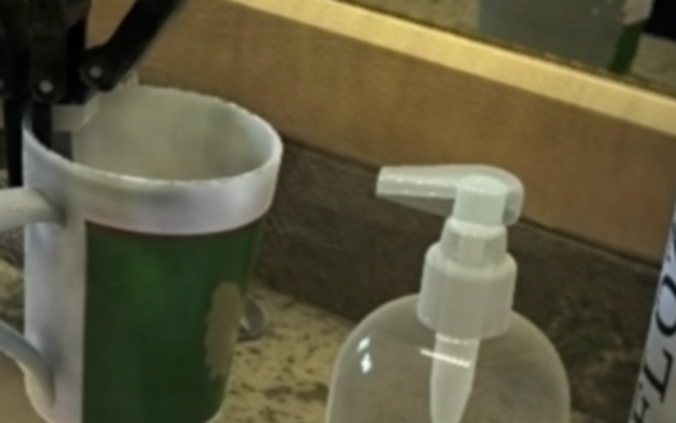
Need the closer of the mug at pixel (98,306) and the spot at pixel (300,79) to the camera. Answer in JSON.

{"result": "mug at pixel (98,306)"}

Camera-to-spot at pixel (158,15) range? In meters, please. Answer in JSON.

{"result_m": 0.545}

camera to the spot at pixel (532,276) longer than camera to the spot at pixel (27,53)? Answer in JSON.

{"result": true}

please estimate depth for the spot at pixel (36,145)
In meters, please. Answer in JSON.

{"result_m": 0.548}

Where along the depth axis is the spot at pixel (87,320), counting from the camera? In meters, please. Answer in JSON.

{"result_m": 0.560}

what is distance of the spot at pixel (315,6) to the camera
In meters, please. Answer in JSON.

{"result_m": 0.730}

